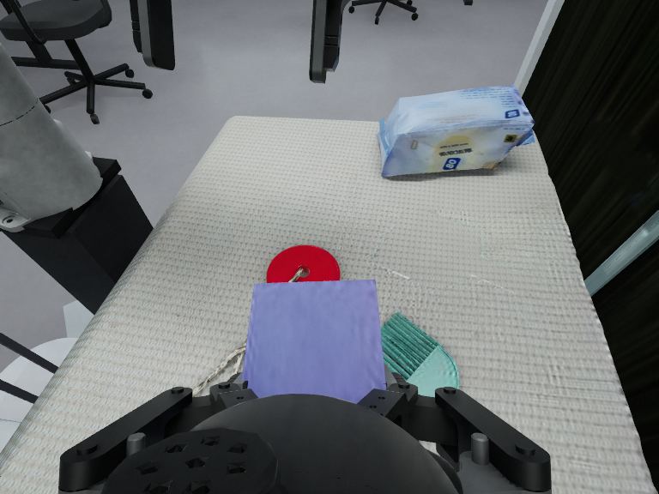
From this vantage point, how far off is pixel column 519, row 444?
[A] 2 centimeters
[B] 5 centimeters
[C] 1 centimeter
[D] 10 centimeters
D
How far does the camera sit from pixel column 432, row 99?
[A] 60 centimeters
[B] 27 centimeters
A
what is distance of pixel column 420, row 367 to the camera
[A] 38 centimeters
[B] 20 centimeters
A
From the viewpoint of this shot, is pixel column 315, row 8 under 40 centimeters away?
[A] Yes
[B] No
A
From where this photo was taken, how far away is pixel column 2, row 215?
[A] 51 centimeters
[B] 105 centimeters
A
Tell me the distance between the camera and pixel column 21, row 206.
[A] 32 centimeters
[B] 49 centimeters
B
Estimate depth: pixel column 86, row 198.
[A] 12 centimeters
[B] 33 centimeters
[C] 20 centimeters
[D] 54 centimeters
D
